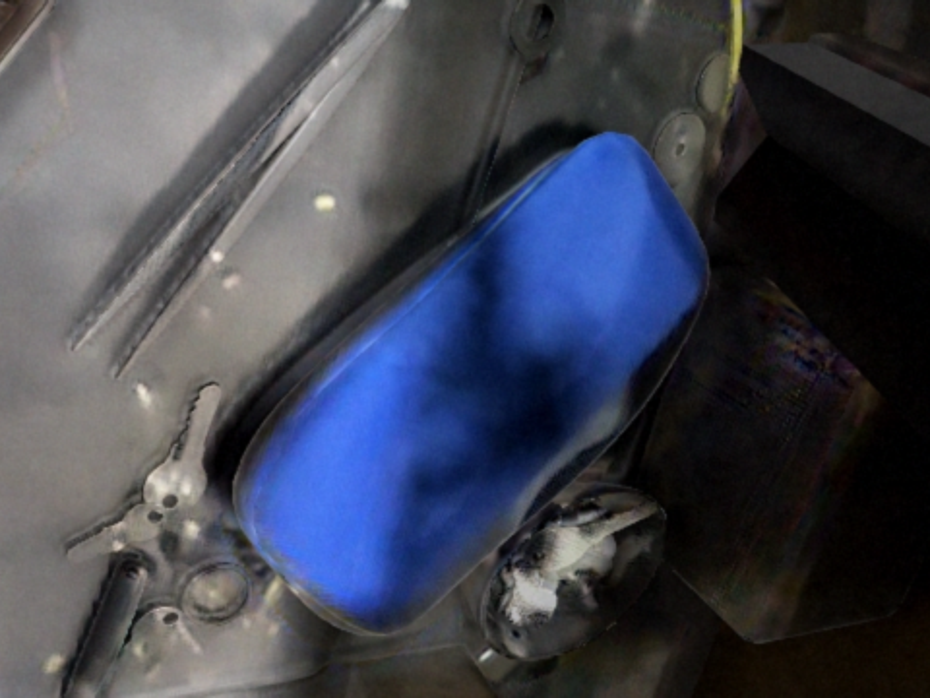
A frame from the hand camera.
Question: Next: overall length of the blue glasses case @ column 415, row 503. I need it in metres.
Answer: 0.159 metres

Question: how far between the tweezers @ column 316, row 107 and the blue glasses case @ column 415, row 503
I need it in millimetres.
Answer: 117 millimetres

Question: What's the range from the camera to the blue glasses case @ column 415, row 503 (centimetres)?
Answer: 29.8 centimetres

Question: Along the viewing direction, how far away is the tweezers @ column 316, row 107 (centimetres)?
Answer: 26.3 centimetres

